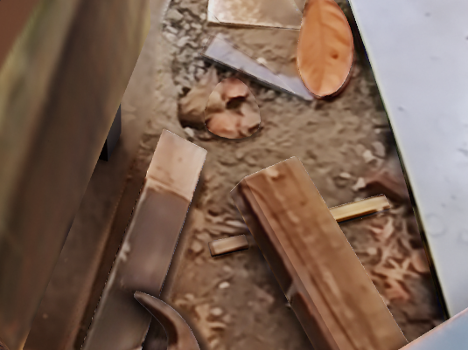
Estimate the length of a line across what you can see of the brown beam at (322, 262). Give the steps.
Actual size ≈ 7.3 cm
Edge pixels: (281, 287), (351, 246)
Size in pixels = sqrt((351 - 281)^2 + (287 - 246)^2) = 81 px
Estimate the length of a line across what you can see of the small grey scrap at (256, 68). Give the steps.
Actual size ≈ 10.4 cm
Edge pixels: (205, 43), (285, 83)
Size in pixels = sqrt((285 - 205)^2 + (83 - 43)^2) = 89 px
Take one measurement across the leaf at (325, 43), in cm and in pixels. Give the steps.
Actual size ≈ 6.5 cm
Edge pixels: (298, 41), (354, 46)
Size in pixels = sqrt((354 - 298)^2 + (46 - 41)^2) = 56 px
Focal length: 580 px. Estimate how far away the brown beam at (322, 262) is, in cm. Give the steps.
Depth = focal length * actual size / size in pixels = 580 * 7.3 / 81 = 52.3 cm
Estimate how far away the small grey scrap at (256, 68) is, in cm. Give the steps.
Depth = focal length * actual size / size in pixels = 580 * 10.4 / 89 = 67.8 cm
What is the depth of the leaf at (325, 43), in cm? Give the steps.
Depth = focal length * actual size / size in pixels = 580 * 6.5 / 56 = 67.3 cm
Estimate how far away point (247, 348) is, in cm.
52.9
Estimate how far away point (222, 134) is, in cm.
62.0
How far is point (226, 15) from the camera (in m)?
0.700
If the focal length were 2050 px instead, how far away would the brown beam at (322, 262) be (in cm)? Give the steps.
Depth = focal length * actual size / size in pixels = 2050 * 7.3 / 81 = 184.8 cm
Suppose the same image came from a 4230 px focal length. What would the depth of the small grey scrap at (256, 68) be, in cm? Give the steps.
Depth = focal length * actual size / size in pixels = 4230 * 10.4 / 89 = 494.3 cm
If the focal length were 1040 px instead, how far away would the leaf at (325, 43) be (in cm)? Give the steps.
Depth = focal length * actual size / size in pixels = 1040 * 6.5 / 56 = 120.7 cm
